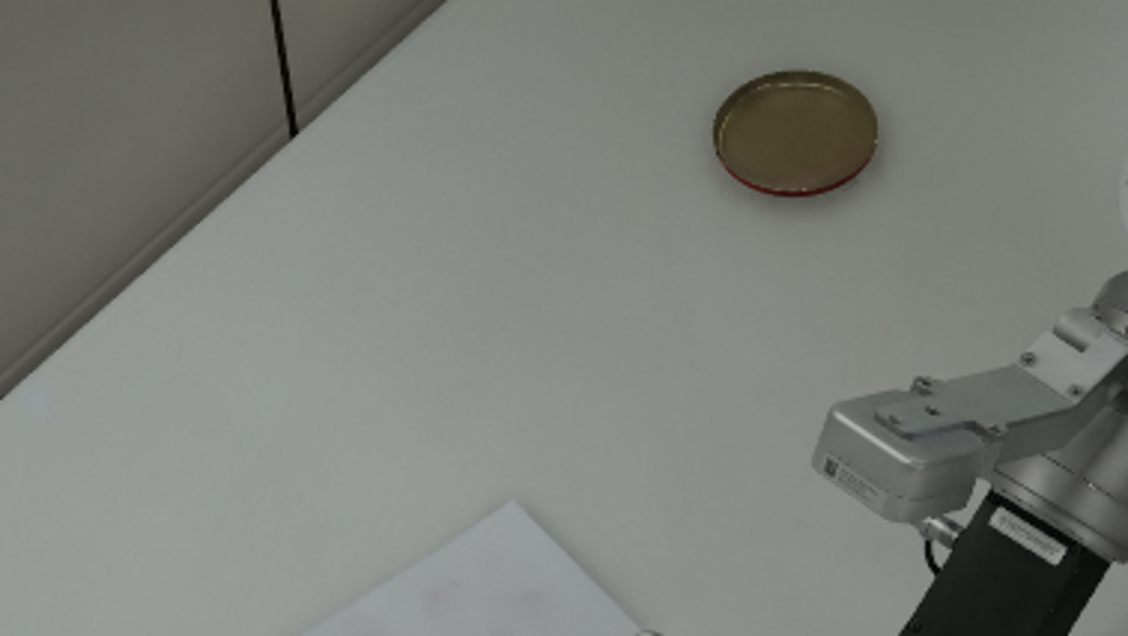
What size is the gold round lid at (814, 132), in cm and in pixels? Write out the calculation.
Physical span: about 6.5 cm
Edges: (713, 132), (876, 132)
Span in the image = 876 - 713 = 163 px
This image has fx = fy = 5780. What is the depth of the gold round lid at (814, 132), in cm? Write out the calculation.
Distance = focal length * physical span / span in the image = 5780 * 6.5 / 163 = 230.5 cm
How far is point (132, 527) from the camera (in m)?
2.203
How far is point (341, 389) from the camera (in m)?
2.242
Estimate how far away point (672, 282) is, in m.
2.271
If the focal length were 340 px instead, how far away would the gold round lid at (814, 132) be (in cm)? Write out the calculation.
Distance = focal length * physical span / span in the image = 340 * 6.5 / 163 = 13.6 cm
